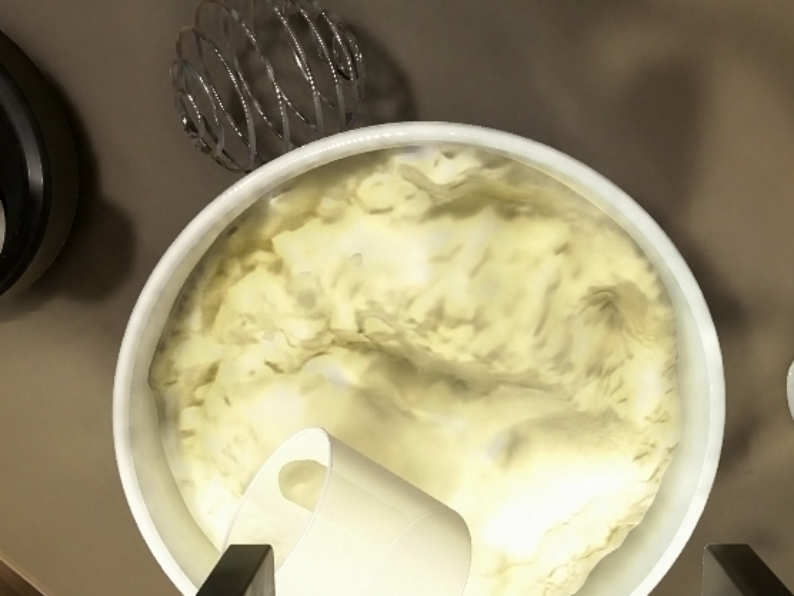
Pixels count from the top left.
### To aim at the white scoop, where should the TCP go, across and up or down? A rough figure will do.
left: 0.02m, then down: 0.02m

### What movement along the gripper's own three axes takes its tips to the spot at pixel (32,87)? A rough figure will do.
left: 0.13m, then up: 0.10m, then forward: 0.11m

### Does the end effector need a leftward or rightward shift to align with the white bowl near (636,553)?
right

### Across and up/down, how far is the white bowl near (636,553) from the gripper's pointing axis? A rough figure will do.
right: 0.05m, then down: 0.04m

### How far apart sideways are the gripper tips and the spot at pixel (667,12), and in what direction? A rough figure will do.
right: 0.06m

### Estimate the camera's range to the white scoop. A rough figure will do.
about 0.20m

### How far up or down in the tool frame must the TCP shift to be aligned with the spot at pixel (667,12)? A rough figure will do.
up: 0.13m

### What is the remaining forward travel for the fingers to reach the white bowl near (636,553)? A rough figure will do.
about 0.10m

